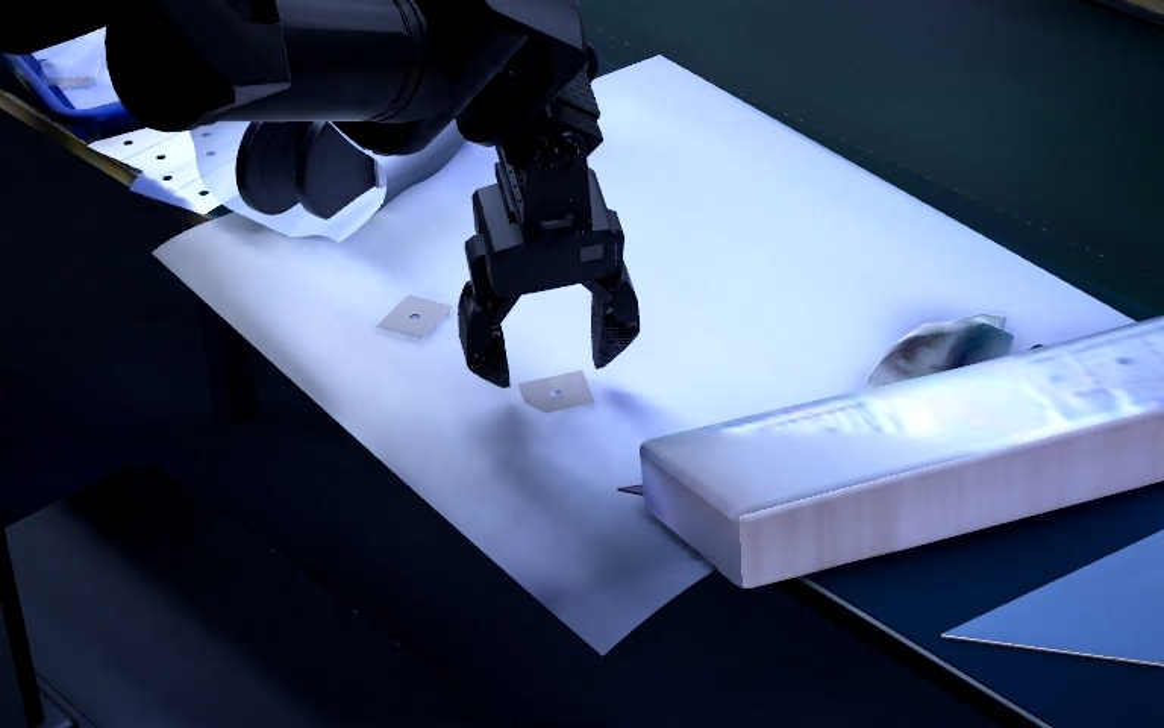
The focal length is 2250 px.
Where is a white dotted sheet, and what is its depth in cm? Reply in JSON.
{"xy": [181, 194], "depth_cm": 175.8}
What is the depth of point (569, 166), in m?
1.289
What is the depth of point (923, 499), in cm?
136.5
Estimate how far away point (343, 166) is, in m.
1.690
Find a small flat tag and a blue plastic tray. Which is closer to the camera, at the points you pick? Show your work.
Small flat tag: pixel (573, 387), depth ~ 152.3 cm
Blue plastic tray: pixel (103, 117), depth ~ 179.7 cm
Compare the depths: 152.3 < 179.7
Answer: small flat tag
